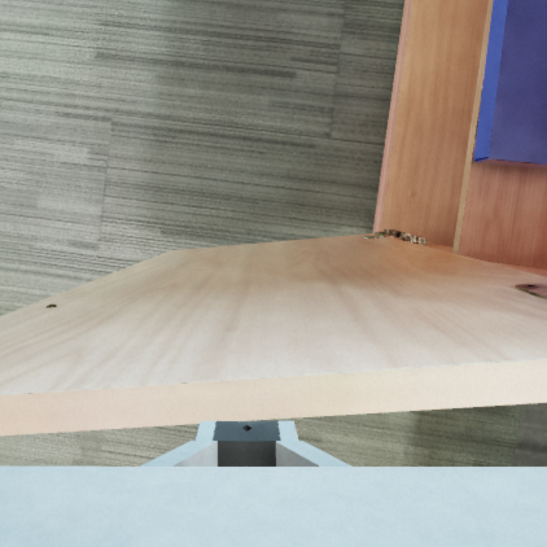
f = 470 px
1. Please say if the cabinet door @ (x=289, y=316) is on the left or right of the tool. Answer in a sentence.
Compared with the jaws, the cabinet door @ (x=289, y=316) is off to the right.
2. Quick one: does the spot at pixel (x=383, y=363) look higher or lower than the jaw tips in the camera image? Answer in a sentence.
In the camera image, the spot at pixel (x=383, y=363) appears higher than the jaw tips.
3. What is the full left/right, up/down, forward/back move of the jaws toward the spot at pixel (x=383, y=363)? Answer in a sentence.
Getting the fingertips onto the spot at pixel (x=383, y=363) requires moving 58 millimeters right, 11 millimeters up and 52 millimeters forward.
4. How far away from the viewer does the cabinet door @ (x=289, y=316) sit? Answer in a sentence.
The cabinet door @ (x=289, y=316) has a depth from the camera of 301 millimeters.
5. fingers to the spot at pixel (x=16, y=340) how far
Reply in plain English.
Straight-line range from the fingertips to the spot at pixel (x=16, y=340): 218 millimeters.
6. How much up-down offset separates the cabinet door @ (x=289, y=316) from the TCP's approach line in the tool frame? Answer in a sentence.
In the tool frame, the up-or-down offset from the tool line to the cabinet door @ (x=289, y=316) is 13 millimeters up.
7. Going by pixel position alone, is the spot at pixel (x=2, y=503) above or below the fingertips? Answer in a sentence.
The spot at pixel (x=2, y=503) appears below the fingertips in the image.
